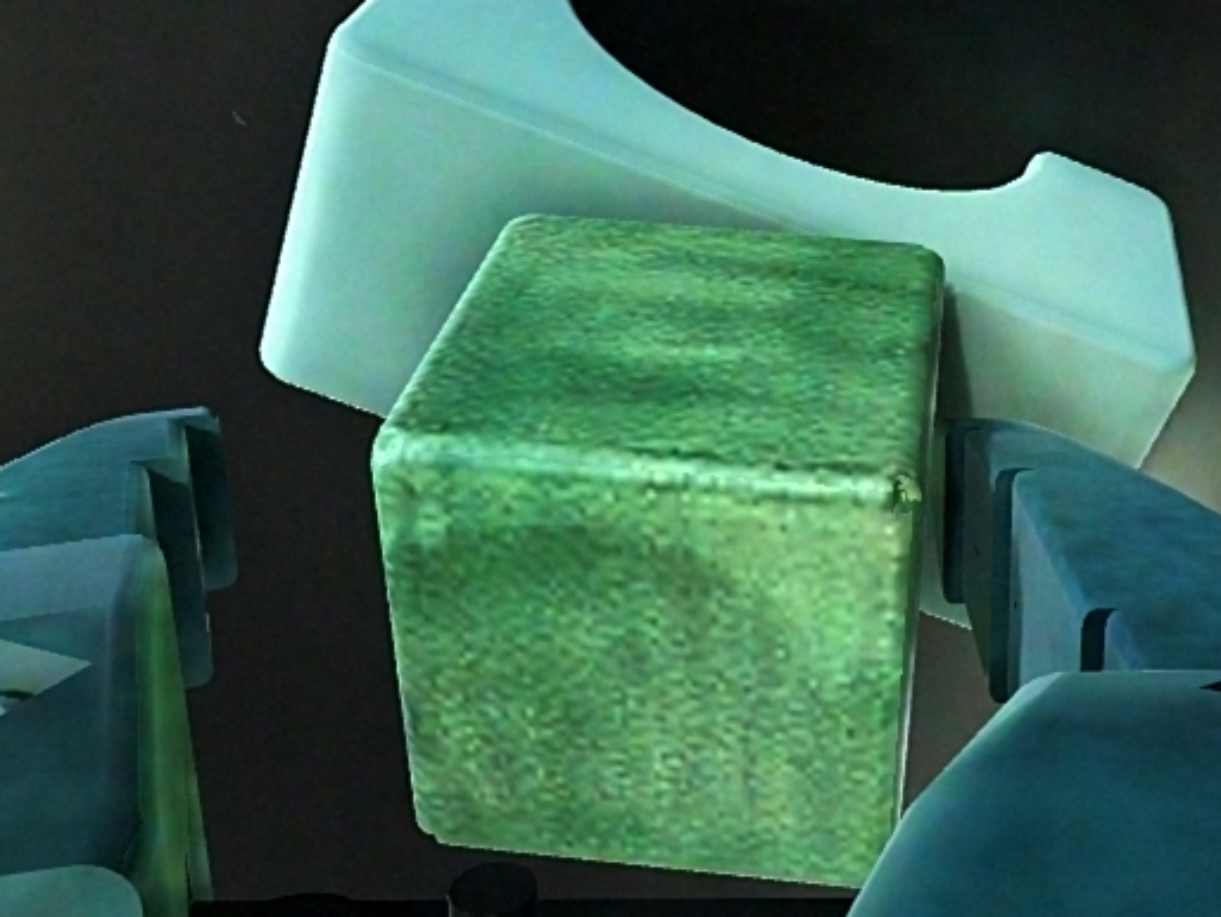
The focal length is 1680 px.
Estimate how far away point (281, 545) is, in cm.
16.6
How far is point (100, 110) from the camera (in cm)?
14.4
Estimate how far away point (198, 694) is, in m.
0.178
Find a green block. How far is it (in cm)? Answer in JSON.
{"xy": [742, 424], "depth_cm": 8.9}
